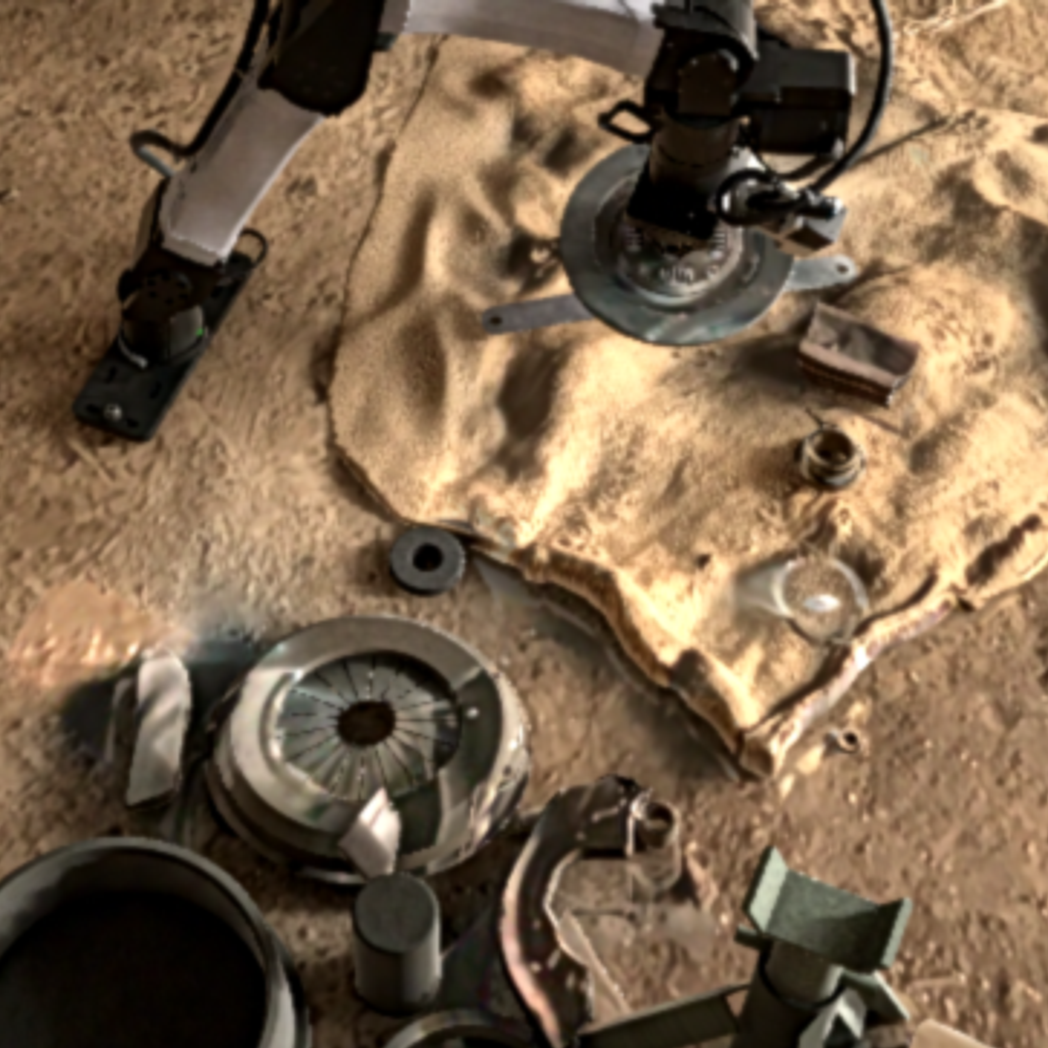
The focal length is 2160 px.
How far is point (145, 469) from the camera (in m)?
1.683
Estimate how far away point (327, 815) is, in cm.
146.6
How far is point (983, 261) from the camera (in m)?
1.748
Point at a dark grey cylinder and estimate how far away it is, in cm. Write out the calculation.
Pixel: (408, 988)
Endpoints: (352, 947), (438, 943)
Size in the image = √((438 − 352)² + (947 − 943)²) = 86 px
Real size ≈ 5.5 cm
Depth = focal length × real size ÷ size in the image = 2160 × 5.5 ÷ 86 = 138.1 cm
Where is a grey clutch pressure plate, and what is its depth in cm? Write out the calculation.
Pixel: (463, 697)
Endpoints: (205, 750), (534, 750)
Size in the image = 534 − 205 = 329 px
Real size ≈ 23.0 cm
Depth = focal length × real size ÷ size in the image = 2160 × 23.0 ÷ 329 = 151.0 cm
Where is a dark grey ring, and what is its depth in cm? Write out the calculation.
Pixel: (448, 552)
Endpoints: (390, 561), (461, 561)
Size in the image = 461 − 390 = 71 px
Real size ≈ 5.3 cm
Depth = focal length × real size ÷ size in the image = 2160 × 5.3 ÷ 71 = 161.2 cm
